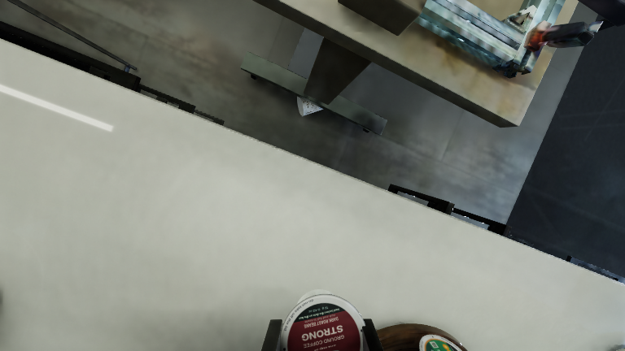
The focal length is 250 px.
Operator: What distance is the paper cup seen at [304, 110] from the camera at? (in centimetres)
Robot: The paper cup seen at [304, 110] sits about 102.0 centimetres away.
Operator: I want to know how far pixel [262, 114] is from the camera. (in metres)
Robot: 1.076 metres from the camera.
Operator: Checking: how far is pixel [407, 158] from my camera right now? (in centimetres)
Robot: Pixel [407, 158] sits about 117.6 centimetres away.
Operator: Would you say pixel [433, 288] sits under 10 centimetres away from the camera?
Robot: Nope.
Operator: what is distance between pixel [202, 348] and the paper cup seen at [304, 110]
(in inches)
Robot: ~34.9 inches
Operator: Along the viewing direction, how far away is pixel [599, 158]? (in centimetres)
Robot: Roughly 130.6 centimetres.
